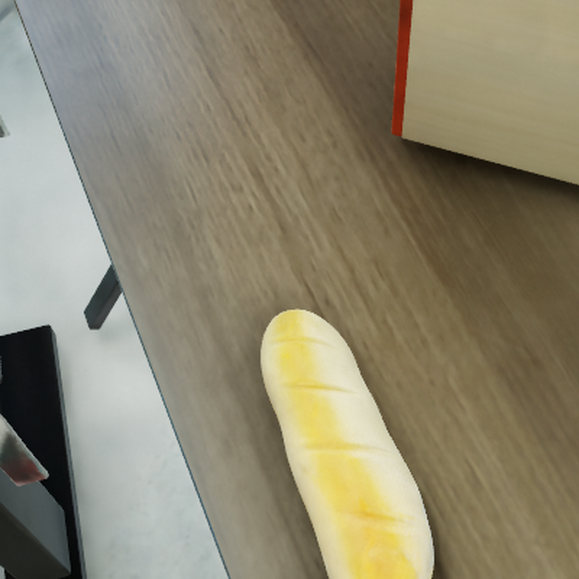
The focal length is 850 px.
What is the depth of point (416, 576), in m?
0.233
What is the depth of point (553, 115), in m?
0.296
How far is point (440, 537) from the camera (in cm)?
25.7
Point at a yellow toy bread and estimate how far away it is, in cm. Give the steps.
Pixel: (335, 406)
Opposite edges: (290, 468), (389, 434)
Size in the image = √((389 - 290)² + (468 - 434)²) = 105 px
True size ≈ 3.1 cm
Depth = focal length · true size / size in the image = 850 · 3.1 / 105 = 25.1 cm
